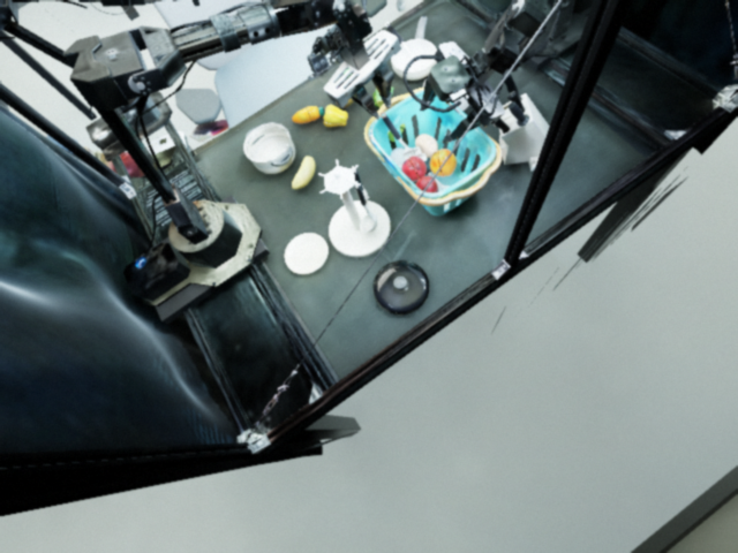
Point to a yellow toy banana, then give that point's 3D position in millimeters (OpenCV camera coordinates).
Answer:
[301,179], at (-159, -229, 918)

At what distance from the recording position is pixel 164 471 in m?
0.51

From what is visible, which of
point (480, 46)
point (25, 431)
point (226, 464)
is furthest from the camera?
point (480, 46)

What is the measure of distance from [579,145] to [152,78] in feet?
2.69

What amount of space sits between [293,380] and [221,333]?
0.650 ft

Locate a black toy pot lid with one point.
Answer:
[397, 286]

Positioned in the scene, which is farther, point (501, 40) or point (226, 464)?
point (226, 464)

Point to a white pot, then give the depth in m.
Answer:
(277, 142), 1.006 m

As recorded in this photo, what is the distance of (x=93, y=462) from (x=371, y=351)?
0.48 metres

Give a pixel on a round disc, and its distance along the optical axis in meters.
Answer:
[316, 249], 0.872 meters

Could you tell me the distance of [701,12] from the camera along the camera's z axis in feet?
2.54

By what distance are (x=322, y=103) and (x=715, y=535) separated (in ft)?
5.04

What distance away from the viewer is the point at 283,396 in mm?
771

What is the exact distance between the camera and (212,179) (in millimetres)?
1003

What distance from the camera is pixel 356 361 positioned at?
770 millimetres

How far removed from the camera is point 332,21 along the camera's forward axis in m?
0.58

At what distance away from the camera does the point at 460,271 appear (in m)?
0.80

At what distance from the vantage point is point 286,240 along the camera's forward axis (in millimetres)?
898

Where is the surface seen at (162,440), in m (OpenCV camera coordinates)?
(-0.284, 0.226, 0.536)

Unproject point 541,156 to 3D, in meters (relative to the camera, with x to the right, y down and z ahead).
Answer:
(0.204, -0.143, 0.462)

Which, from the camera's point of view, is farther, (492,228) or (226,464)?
(492,228)
